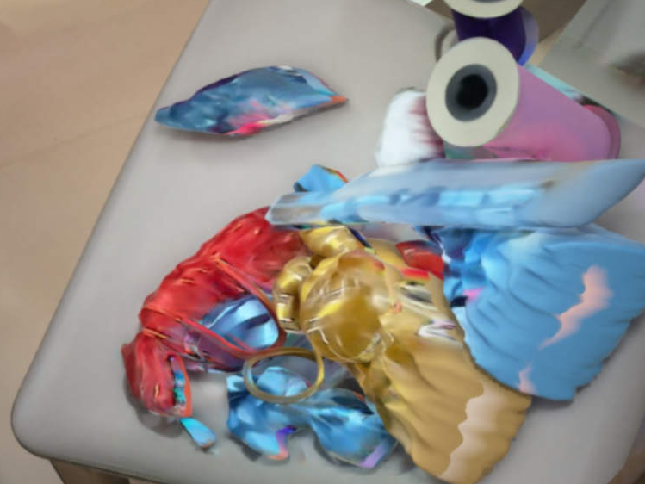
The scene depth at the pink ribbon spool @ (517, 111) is 1.66 metres.
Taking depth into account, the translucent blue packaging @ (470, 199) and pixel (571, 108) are 0.11 metres apart.
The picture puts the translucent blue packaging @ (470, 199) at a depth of 1.66 metres.
